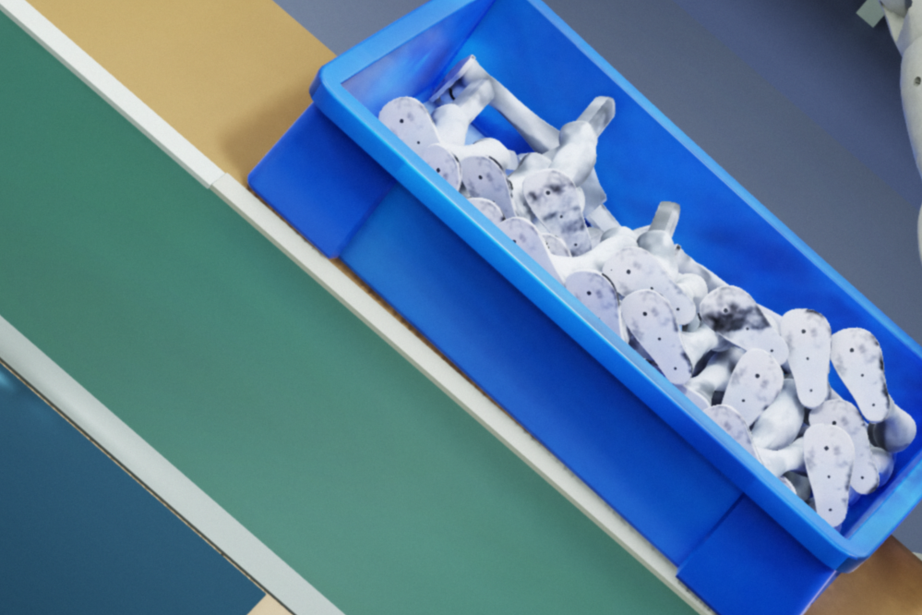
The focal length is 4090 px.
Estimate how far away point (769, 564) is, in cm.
373.6
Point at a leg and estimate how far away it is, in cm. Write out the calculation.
Pixel: (656, 327)
Edges: (643, 289), (699, 360)
Apparent span = sqrt((699 - 643)**2 + (360 - 289)**2) = 90 px
Physical span ~ 8.9 cm
Distance = focal length * physical span / apparent span = 4090 * 8.9 / 90 = 404.5 cm
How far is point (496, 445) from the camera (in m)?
3.773
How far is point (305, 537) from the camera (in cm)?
346.3
